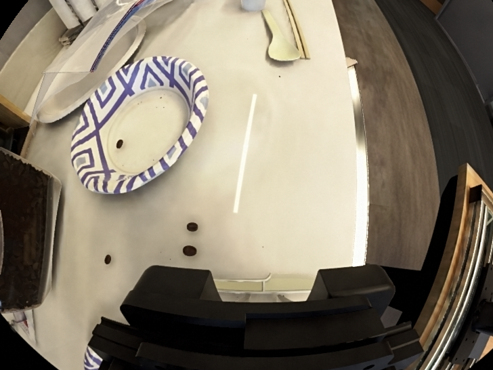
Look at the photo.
<question>what's the forward distance to the pale plastic spoon at (286, 49) from the fingertips along the tool axis
[mm] Just the number.</question>
<answer>152</answer>
<question>My fingers vs the wooden chopstick at (301, 52): how far apart, left to right in mm?</question>
<answer>46 to the right</answer>
<question>What is the forward (approach-axis) distance from the jaw tips to the clear zip bag at (97, 33) in mm? Just the number.</question>
<answer>81</answer>
<question>Which direction along each gripper axis, and how far, to get the fingertips on the nearly empty bowl at (133, 112) in mm?</question>
<answer>145 to the left, then 145 up, then 99 forward</answer>
<question>How far is the clear zip bag at (97, 33) displaced sideways from the gripper fingers in mm?</question>
<answer>188 to the left</answer>
<question>Is the spot at pixel (210, 96) less than 97 millimetres from where the fingers end? True or false?</question>
<answer>false</answer>
<question>how far to strafe and how far to raise or lower to aim at the spot at pixel (149, 254)
[mm]</question>
<answer>100 to the left, then 23 up</answer>
<question>How much approach distance remains between the fingertips and the wooden chopstick at (301, 52) in mm? Just the number.</question>
<answer>152</answer>
